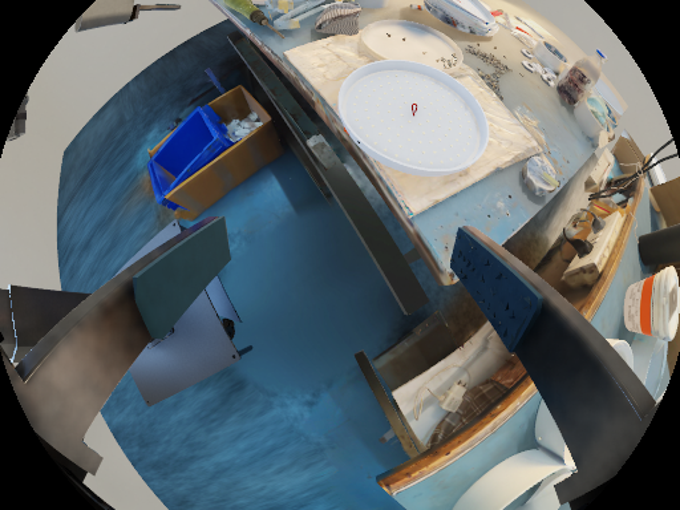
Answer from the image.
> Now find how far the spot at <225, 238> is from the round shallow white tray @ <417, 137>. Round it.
9 in
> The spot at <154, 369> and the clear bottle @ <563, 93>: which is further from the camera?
the spot at <154, 369>
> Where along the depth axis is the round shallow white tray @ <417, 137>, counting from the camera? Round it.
9 in
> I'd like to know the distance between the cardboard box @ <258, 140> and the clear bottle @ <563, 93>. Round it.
41 in
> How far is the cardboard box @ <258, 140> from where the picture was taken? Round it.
36 in
